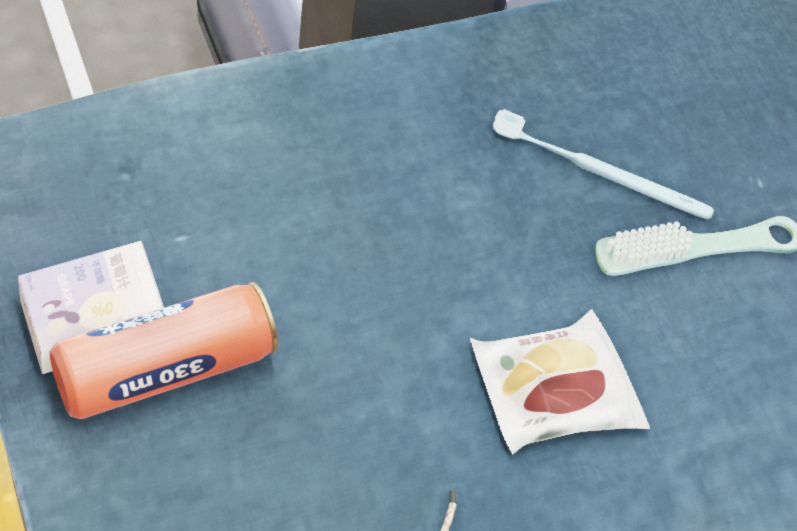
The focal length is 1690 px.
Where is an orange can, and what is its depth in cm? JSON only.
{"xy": [115, 350], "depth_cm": 114.7}
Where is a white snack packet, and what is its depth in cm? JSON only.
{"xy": [573, 399], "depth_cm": 118.7}
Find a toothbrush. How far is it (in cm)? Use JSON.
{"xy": [511, 129], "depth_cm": 133.2}
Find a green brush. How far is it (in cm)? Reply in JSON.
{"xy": [642, 253], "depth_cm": 126.6}
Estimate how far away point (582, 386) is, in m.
1.193
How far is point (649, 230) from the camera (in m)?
1.278
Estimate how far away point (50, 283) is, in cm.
120.1
